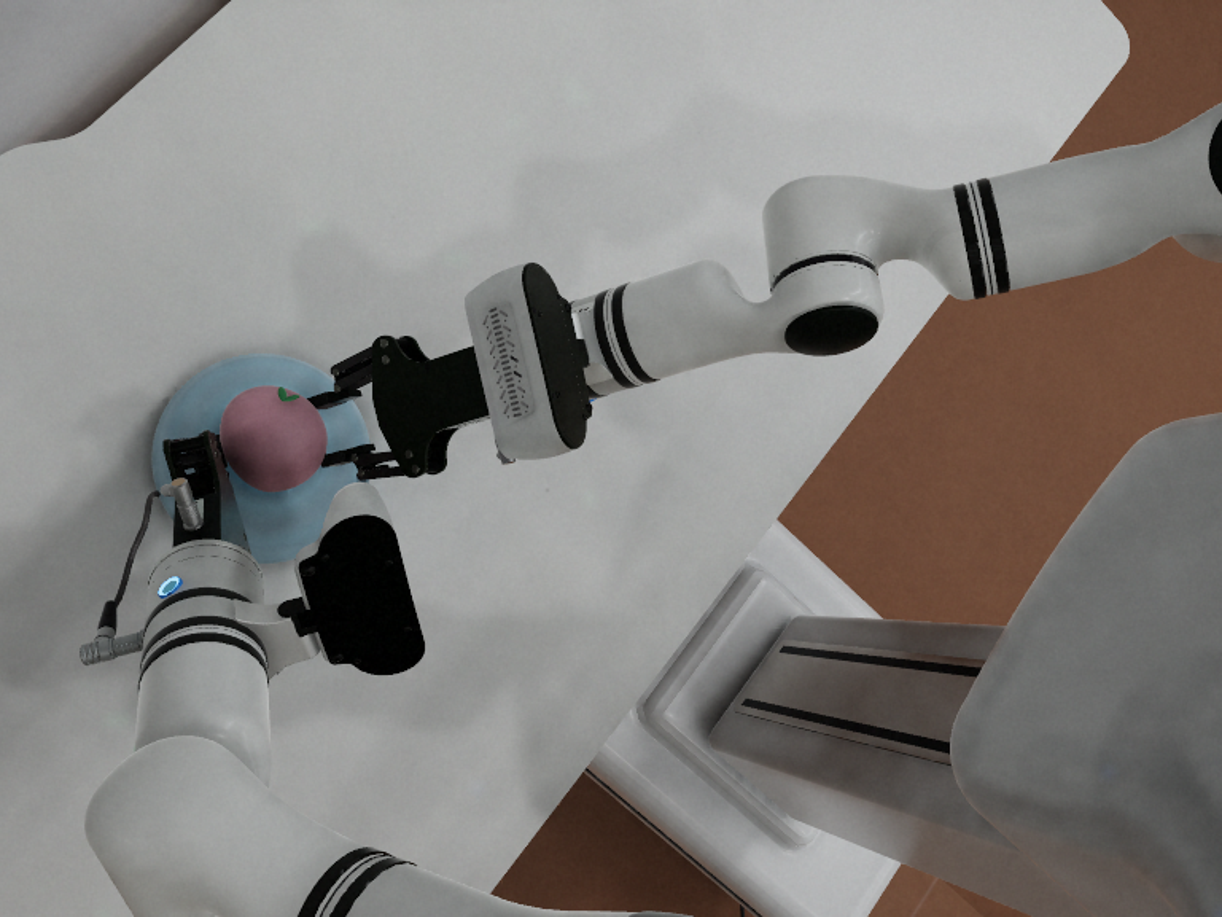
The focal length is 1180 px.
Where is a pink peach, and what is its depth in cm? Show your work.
Pixel: (279, 456)
Opposite edges: (249, 388), (297, 485)
Size in pixels = √((297 − 249)² + (485 − 388)²) = 108 px
Actual size ≈ 6.7 cm
Distance from the camera = focal length × actual size ÷ size in pixels = 1180 × 6.7 ÷ 108 = 73.2 cm
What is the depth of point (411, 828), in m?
0.847
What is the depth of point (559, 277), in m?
0.925
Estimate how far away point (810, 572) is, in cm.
147.7
